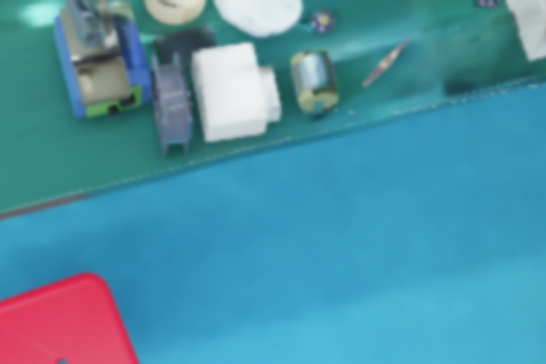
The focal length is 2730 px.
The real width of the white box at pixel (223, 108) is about 0.13 m.
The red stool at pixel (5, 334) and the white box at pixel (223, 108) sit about 0.51 m from each other.
